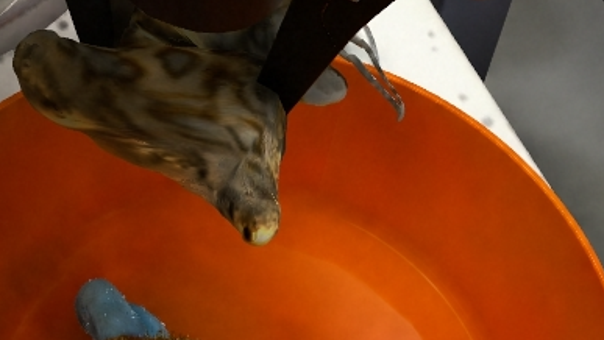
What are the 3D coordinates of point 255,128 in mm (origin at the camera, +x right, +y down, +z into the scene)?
(-8, -7, 270)

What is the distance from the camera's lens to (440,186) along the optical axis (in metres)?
0.353

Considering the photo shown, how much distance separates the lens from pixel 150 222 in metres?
0.367

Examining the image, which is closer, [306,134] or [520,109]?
[306,134]

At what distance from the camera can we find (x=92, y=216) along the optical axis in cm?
36.3

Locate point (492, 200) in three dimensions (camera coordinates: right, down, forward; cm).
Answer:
(4.1, 0.7, 34.5)

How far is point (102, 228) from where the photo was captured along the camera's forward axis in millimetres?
364

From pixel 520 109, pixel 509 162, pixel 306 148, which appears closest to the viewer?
pixel 509 162

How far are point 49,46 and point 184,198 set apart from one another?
103 millimetres

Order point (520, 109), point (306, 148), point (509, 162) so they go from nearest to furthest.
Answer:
point (509, 162), point (306, 148), point (520, 109)

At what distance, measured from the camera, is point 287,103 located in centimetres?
28.1

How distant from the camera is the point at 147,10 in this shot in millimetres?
185

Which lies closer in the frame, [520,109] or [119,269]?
[119,269]

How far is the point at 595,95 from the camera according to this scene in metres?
1.073

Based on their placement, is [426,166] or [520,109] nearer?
[426,166]

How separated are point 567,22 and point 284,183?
75.9 centimetres

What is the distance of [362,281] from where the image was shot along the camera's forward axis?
0.365 meters

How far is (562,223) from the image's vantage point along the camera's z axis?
1.092 ft

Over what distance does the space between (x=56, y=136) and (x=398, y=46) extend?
0.356 feet

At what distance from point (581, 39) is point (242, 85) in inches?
33.10

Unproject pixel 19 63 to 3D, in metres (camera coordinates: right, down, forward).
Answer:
(-0.047, -0.018, 0.270)

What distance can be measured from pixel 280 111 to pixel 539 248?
0.085 metres

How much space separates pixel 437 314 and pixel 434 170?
1.34 inches
